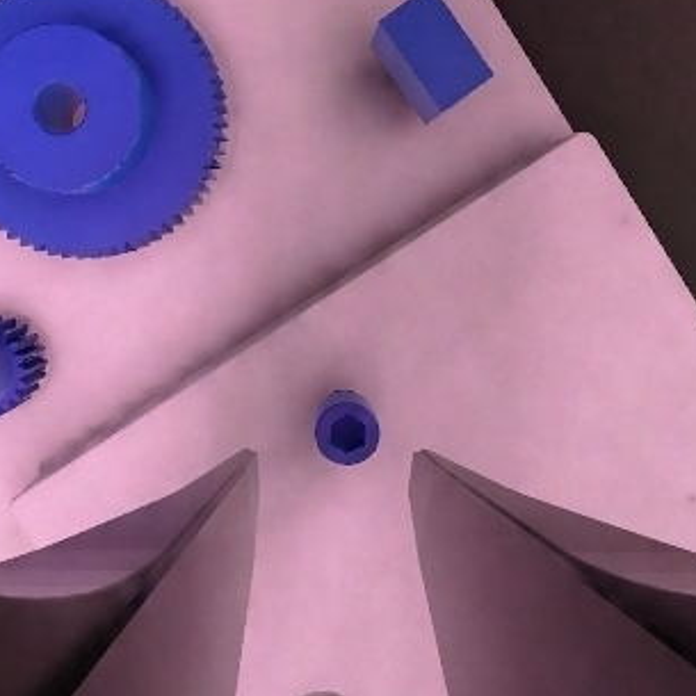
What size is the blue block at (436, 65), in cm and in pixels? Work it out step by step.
Real size: about 2.1 cm
Endpoints: (397, 9), (460, 100)
Apparent size = sqrt((460 - 397)^2 + (100 - 9)^2) = 111 px
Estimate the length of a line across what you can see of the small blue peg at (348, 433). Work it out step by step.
Real size: about 1.4 cm
Endpoints: (348, 390), (348, 464)
Apparent size = 464 - 390 = 74 px
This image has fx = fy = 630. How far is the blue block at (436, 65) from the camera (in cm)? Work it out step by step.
Depth = focal length * real size / apparent size = 630 * 2.1 / 111 = 11.9 cm
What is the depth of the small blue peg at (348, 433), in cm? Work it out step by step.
Depth = focal length * real size / apparent size = 630 * 1.4 / 74 = 11.9 cm
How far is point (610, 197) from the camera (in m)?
0.13
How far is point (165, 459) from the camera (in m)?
0.14
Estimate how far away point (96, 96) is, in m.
0.12
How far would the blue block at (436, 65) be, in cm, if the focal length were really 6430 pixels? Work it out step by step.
Depth = focal length * real size / apparent size = 6430 * 2.1 / 111 = 121.6 cm
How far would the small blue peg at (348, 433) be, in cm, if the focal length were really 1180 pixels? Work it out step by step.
Depth = focal length * real size / apparent size = 1180 * 1.4 / 74 = 22.3 cm
